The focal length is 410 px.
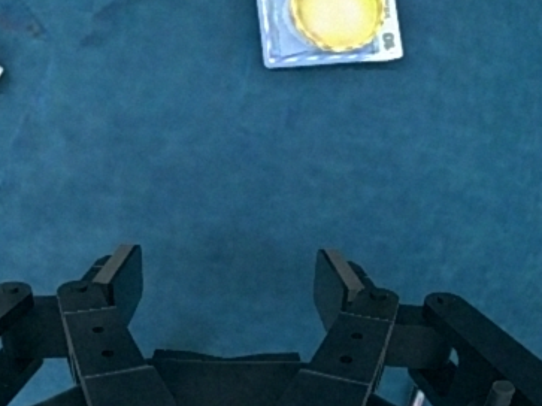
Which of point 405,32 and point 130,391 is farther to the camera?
point 405,32

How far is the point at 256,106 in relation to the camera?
0.725ft

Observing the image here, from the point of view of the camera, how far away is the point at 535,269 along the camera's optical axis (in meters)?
0.266

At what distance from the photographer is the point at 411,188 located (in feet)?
0.788

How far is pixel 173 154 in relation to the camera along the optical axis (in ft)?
0.736

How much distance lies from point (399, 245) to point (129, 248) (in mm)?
171

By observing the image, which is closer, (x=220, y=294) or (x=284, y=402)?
(x=284, y=402)

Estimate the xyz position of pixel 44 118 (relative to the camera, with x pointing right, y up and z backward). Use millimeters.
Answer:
(-134, 47, -213)

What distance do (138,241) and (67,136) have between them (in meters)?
0.075

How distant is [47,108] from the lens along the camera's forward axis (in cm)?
21.1

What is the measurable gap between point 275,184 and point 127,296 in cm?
12.4

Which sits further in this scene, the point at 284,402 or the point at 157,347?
the point at 157,347

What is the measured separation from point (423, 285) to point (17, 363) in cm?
23.7

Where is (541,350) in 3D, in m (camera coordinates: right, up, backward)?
(0.233, -0.134, -0.289)

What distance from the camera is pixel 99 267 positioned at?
5.03 inches

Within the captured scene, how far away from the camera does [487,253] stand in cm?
25.7

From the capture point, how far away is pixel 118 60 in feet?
0.683
